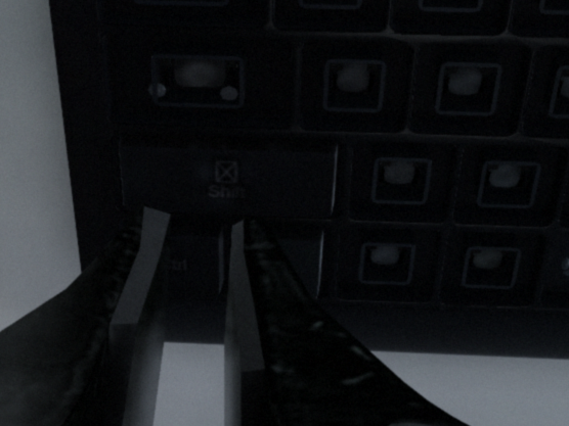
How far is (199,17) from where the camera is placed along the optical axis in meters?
0.16

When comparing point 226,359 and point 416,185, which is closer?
point 226,359

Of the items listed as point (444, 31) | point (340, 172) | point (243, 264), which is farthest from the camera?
point (340, 172)

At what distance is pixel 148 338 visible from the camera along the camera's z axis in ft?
0.38

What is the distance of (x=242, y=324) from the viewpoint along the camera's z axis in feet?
0.33

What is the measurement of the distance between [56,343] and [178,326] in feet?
0.36

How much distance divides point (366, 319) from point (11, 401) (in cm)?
12.6

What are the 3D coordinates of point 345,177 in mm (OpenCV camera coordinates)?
(11, -6, 175)

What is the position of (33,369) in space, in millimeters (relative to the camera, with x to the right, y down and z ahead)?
(-22, 14, 85)

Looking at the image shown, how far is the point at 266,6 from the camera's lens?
0.15 meters

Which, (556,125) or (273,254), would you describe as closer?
(273,254)

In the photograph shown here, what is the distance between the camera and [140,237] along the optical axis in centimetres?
12.9

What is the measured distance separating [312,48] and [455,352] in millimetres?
77

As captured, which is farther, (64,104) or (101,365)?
(64,104)

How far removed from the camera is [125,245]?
12.4 cm

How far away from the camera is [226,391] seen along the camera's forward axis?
13.6cm

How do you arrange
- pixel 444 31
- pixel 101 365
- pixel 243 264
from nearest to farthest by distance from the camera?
pixel 101 365
pixel 243 264
pixel 444 31

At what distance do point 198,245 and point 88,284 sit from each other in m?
0.07

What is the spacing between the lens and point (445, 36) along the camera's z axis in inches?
6.22

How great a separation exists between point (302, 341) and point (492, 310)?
0.10 meters

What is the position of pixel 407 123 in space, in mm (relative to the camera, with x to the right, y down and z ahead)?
(21, -16, 168)

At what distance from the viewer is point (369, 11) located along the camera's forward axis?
0.16 meters
